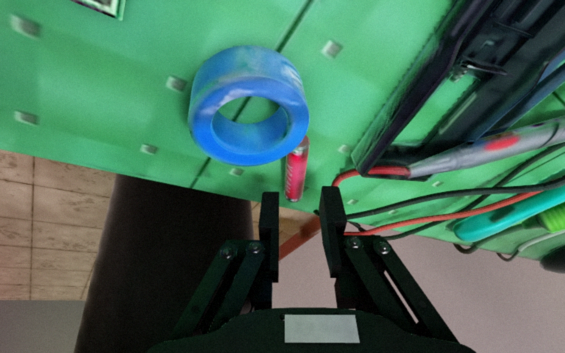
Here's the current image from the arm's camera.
Relative to the camera, is the surface at x=464, y=13 nearer than the red battery at x=293, y=160? Reply YES or NO.
YES.

Which lies at a shorter distance from the camera: the red probe cable at x=424, y=219 or the blue tape roll at x=276, y=139?
The blue tape roll.

The surface at x=158, y=293 vs the black probe cable at x=556, y=184: is the first one farther from the camera? Reply YES or NO.
YES.

Compare the depth of the grey multimeter probe at x=469, y=160 and the surface at x=359, y=245. Which is farther?
The grey multimeter probe at x=469, y=160.

Taking depth into account, what's the distance between the grey multimeter probe at x=469, y=160 and the red battery at x=293, y=160? No need to be exact. Say it as you would aloud.
Eight centimetres.

The red probe cable at x=424, y=219 is how far from the surface at x=359, y=245? No need to be exact. Say it as you would aloud.
Twelve centimetres.

the depth at the surface at x=203, y=70? No need to be exact. Say it as you would aloud.
Nine centimetres.

Say which is nearer to the lens: the surface at x=246, y=77 or the surface at x=531, y=223.
The surface at x=246, y=77.

